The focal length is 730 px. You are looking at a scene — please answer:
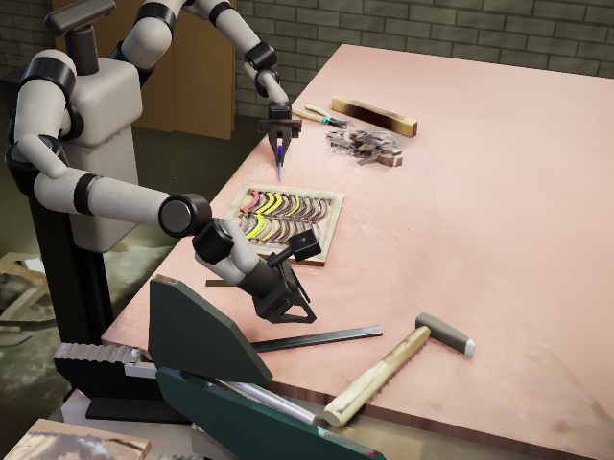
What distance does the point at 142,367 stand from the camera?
3.479 feet

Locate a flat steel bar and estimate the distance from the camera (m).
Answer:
(340, 336), 1.196 m

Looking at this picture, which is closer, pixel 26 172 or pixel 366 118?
pixel 26 172

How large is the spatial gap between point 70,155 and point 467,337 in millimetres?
905

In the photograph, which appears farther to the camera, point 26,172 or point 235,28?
point 235,28

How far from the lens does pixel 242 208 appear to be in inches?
58.91

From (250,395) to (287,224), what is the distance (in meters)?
0.644

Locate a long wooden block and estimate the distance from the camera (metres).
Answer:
[387,123], 1.849 metres

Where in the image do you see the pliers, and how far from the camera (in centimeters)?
(324, 115), 190.2 centimeters

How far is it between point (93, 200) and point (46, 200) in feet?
0.265

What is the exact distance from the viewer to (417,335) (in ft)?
3.856

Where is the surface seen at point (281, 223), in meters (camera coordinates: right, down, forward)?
(-0.051, -0.012, 1.451)

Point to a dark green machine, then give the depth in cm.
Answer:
[204,358], 83.4 cm

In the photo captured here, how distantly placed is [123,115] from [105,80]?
0.091 metres

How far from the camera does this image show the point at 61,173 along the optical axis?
43.62 inches

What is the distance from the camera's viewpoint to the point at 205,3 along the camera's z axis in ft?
5.728

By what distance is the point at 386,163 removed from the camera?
169.8 centimetres

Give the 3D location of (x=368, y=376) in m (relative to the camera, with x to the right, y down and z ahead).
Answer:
(0.093, 0.221, 1.095)

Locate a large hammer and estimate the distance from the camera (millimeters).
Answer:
[335, 415], 1034 millimeters

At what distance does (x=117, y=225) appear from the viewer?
5.517 feet

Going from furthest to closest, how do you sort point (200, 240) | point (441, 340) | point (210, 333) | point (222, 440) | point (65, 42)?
1. point (65, 42)
2. point (441, 340)
3. point (200, 240)
4. point (222, 440)
5. point (210, 333)

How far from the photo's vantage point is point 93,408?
1.094 m
